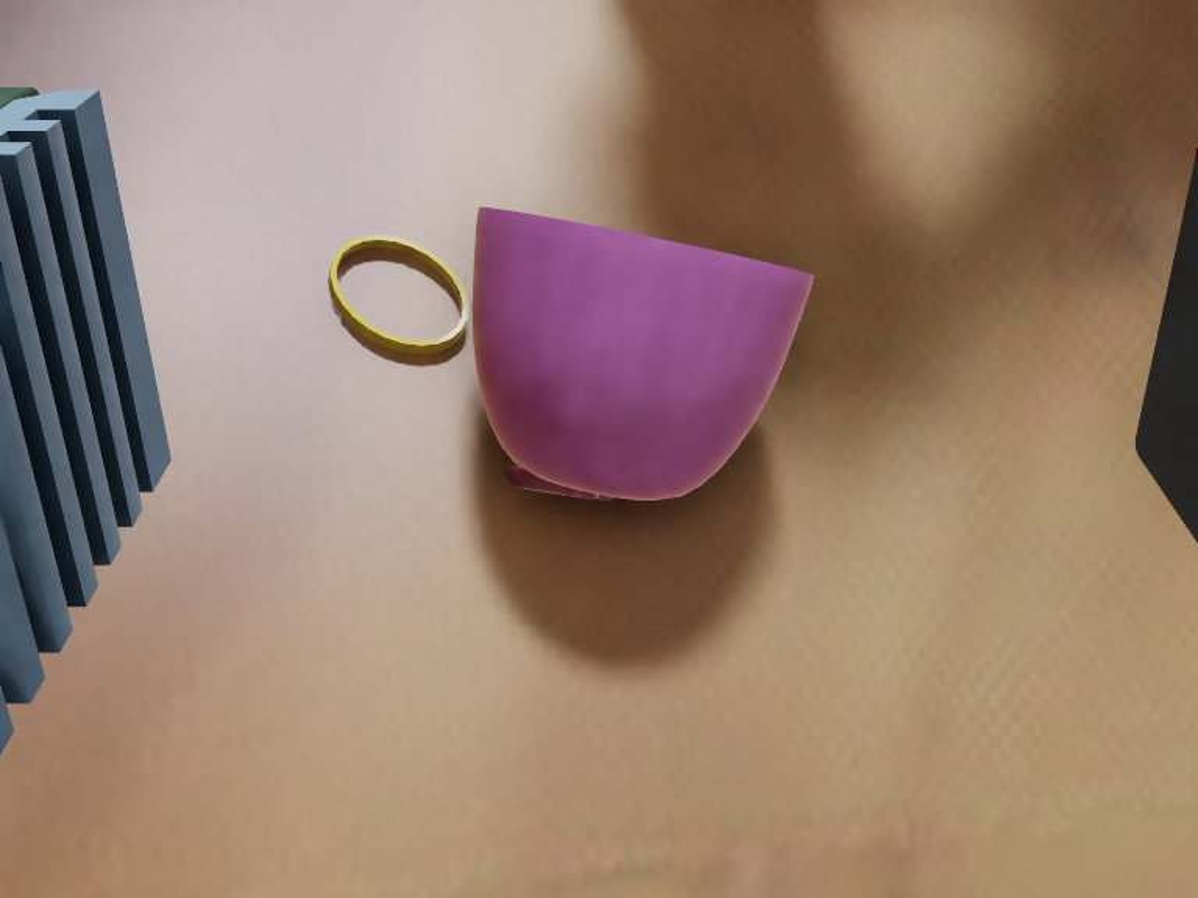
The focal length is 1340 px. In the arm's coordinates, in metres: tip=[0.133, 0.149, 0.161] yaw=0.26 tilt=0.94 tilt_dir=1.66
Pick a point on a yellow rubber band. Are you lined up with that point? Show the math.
Yellow rubber band: at (390, 342)
Where the gripper would land, going straight down: (469, 629)
Gap right in the image ≈ -0.012 m
Gap up in the image ≈ 0.034 m
Image right, in the arm's axes = (cos(yaw), sin(yaw)) = (cos(0.26), sin(0.26)) = (0.966, 0.257)
Image up, in the arm's axes = (-sin(yaw), cos(yaw)) = (-0.257, 0.966)
Move = gap right × image right + gap up × image up = -0.012 × (0.966, 0.257) + 0.034 × (-0.257, 0.966) = (-0.020, 0.030) m
New position = tip + move = (0.133, 0.149) + (-0.020, 0.030) = (0.113, 0.179) m
Length of the move = √((-0.020)² + 0.030²) = 0.036 m
Lined up (within 0.02 m)? 0.036 ≥ 0.02, so no
